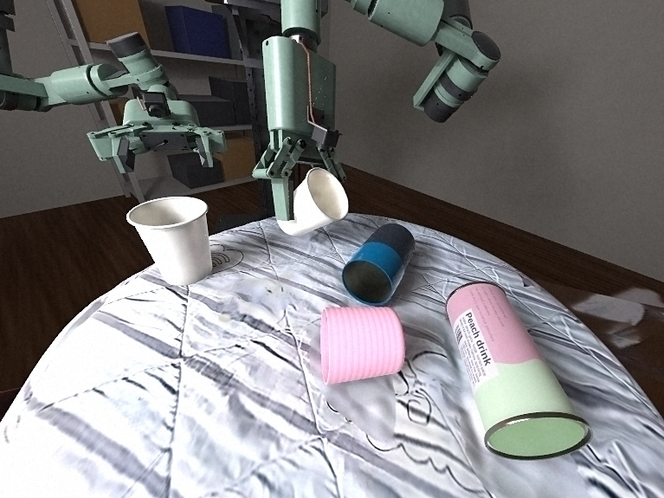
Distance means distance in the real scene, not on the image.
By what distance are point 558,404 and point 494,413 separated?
0.040 metres

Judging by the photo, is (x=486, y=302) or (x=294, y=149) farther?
(x=294, y=149)

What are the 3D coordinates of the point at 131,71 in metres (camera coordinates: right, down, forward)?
(-0.362, -0.332, 0.518)

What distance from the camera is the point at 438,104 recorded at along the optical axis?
0.462 m

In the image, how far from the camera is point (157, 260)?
30.3 cm

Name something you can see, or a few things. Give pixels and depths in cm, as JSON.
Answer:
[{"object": "pink plastic cup", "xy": [343, 344], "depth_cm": 20.1}, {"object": "white paper cup", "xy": [318, 200], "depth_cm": 38.1}]

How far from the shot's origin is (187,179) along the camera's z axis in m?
2.020

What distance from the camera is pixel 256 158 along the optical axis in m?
0.959

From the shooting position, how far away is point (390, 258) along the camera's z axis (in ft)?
0.940

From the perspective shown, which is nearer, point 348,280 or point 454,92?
point 348,280

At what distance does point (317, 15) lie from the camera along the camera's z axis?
300 mm

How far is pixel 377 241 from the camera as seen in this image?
308 millimetres

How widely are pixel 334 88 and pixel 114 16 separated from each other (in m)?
1.795

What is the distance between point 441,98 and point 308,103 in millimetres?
289

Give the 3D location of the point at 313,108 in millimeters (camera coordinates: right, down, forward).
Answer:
(-17, -174, 317)

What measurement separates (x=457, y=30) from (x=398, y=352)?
1.550 feet

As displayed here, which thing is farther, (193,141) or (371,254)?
(193,141)

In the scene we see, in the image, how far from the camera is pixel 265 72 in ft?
0.985
